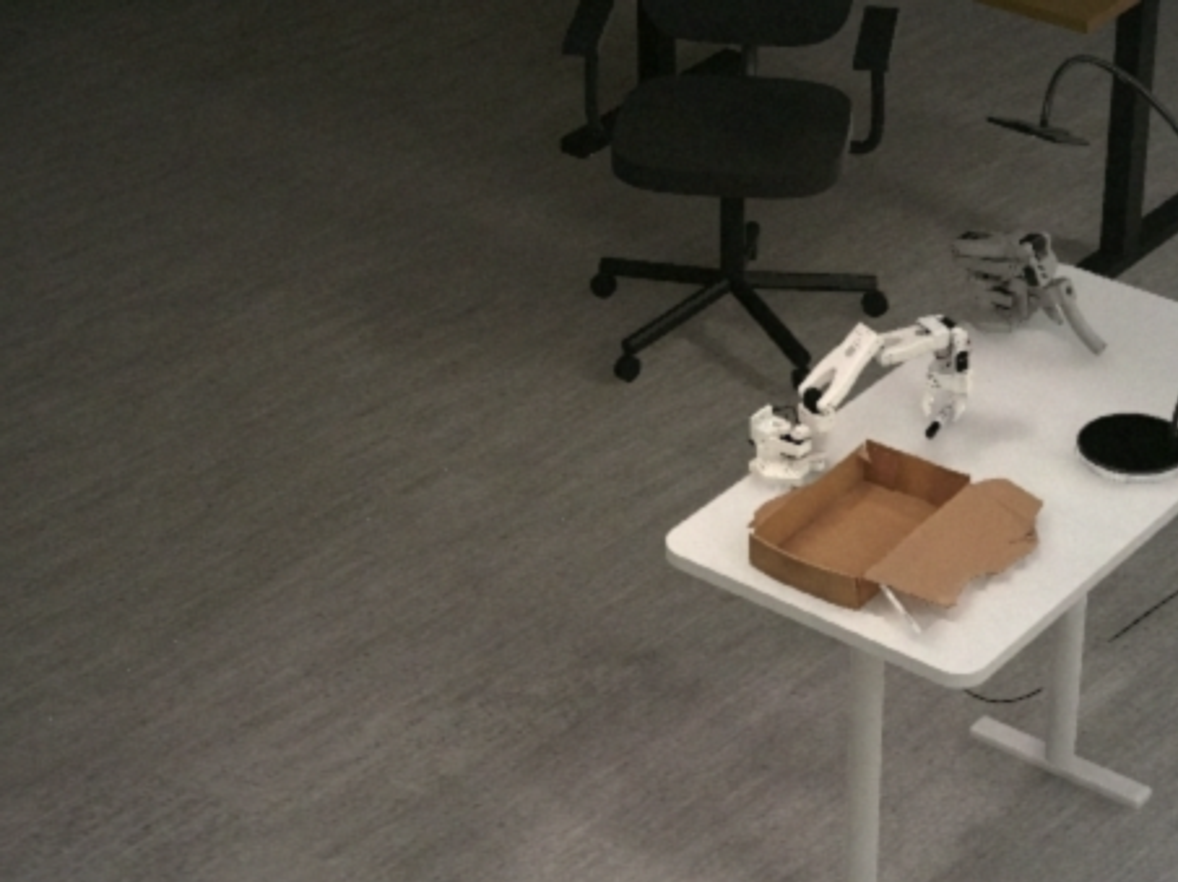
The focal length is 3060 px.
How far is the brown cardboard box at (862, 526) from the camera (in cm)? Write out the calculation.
Real span ≈ 35.9 cm
Edges: (768, 499), (1006, 568)
Apparent span = √((1006 − 768)² + (568 − 499)²) = 248 px
Distance from the camera = focal length × real span ÷ apparent span = 3060 × 35.9 ÷ 248 = 443.0 cm
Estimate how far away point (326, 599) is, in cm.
567.1
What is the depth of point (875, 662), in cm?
450.5
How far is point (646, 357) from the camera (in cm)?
641.5
